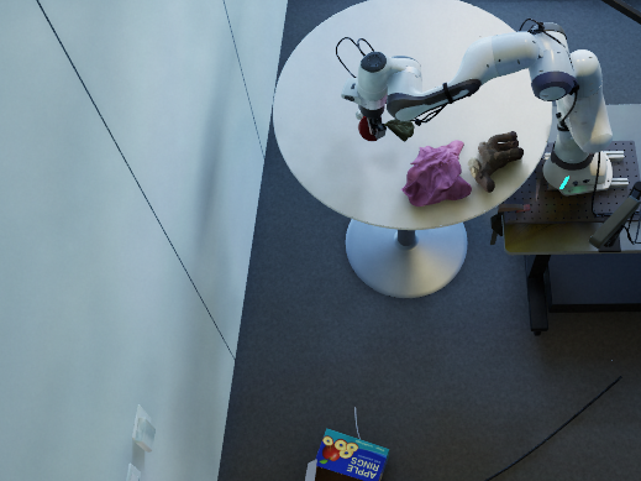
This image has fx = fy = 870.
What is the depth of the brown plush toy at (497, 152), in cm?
284.9
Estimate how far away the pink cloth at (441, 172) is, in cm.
267.2
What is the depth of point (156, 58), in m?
2.358
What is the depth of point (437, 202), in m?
2.691
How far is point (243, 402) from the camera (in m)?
3.622
